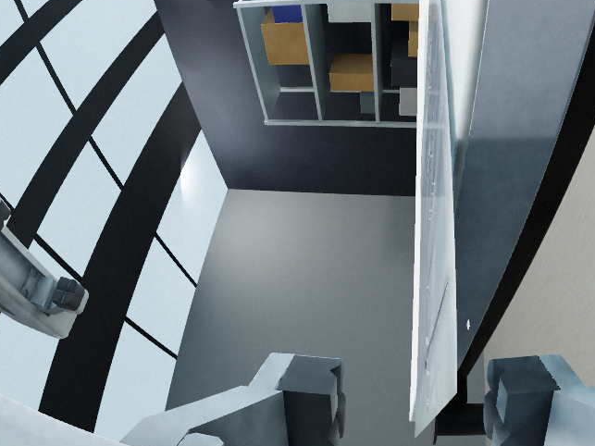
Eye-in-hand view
Question: If I'm looking through this camera, how far away is the thin square sheet at column 442, row 303 in inches? Leave out the unit.
Answer: 3.9

Question: Judge whether the spot at column 6, row 210 lies more than 4 in away from the camera.
Answer: Yes.

Question: What's the straight distance from the thin square sheet at column 442, row 303 over to the spot at column 588, row 66 in inches? Leave out the unit.
Answer: 3.8

Question: Give me the direct distance from the spot at column 506, row 110 to the spot at column 467, row 179. [inches] Leave out the unit.
Answer: 1.0

